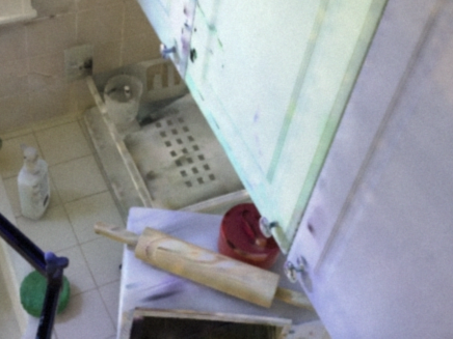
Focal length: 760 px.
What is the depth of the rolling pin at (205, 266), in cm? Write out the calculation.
Actual size ≈ 6.1 cm
Edge pixels: (199, 282), (211, 251)
Apparent size = √((211 - 199)² + (282 - 251)²) = 33 px
Distance from the camera = focal length × actual size / apparent size = 760 × 6.1 / 33 = 140.5 cm
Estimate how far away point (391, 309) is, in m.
0.880
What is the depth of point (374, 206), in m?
0.862
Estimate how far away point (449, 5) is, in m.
0.679
